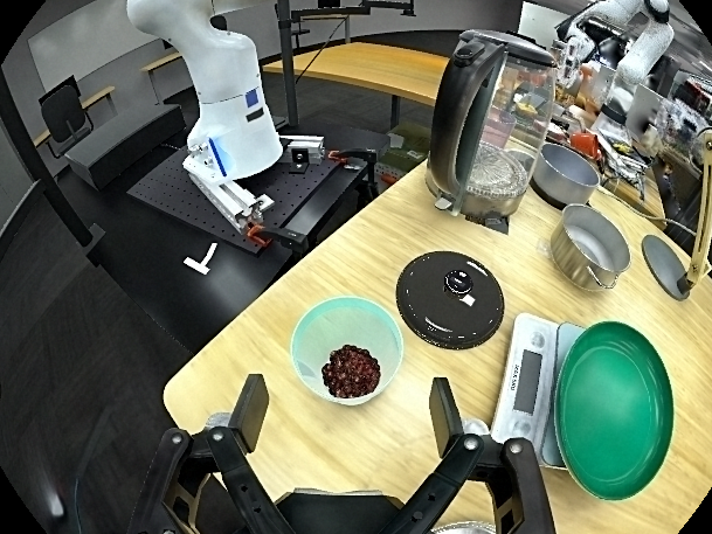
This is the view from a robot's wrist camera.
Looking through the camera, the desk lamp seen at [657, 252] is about 31cm away.
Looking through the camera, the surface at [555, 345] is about 23cm away.
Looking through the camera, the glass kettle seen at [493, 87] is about 22cm away.
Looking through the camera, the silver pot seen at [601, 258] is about 31cm away.
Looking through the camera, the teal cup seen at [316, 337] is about 22cm away.
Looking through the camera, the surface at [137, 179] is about 58cm away.
